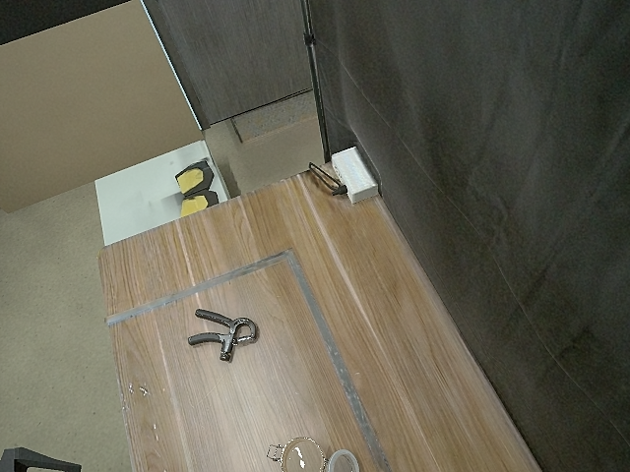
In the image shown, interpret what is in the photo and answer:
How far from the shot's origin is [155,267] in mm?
1188

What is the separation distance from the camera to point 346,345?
103.6 centimetres

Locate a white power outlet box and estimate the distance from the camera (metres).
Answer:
(363, 184), 1.187 metres

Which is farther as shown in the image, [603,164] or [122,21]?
[122,21]

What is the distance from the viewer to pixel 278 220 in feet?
3.993

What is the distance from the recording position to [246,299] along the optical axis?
1.117 meters

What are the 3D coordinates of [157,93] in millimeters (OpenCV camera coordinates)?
(-743, -669, 2236)

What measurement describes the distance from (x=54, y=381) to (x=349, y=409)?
156.1cm

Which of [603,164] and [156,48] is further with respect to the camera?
[156,48]

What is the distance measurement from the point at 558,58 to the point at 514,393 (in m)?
0.652

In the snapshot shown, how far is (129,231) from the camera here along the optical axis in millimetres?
1932

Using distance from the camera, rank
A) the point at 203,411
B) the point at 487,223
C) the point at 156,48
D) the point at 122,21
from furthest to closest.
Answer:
1. the point at 156,48
2. the point at 122,21
3. the point at 203,411
4. the point at 487,223

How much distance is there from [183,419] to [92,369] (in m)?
1.207

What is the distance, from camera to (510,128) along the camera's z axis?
61.9cm

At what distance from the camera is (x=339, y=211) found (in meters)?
1.210

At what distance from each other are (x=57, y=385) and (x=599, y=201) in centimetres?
211.9

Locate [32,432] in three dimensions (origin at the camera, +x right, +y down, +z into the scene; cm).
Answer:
(-112.0, 78.0, 188.9)

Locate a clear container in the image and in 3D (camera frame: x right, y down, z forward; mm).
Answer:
(300, 446), at (-28, 418, 942)

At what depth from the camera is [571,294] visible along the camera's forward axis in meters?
0.600

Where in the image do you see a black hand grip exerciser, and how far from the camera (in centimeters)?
(217, 319), 107.7 centimeters
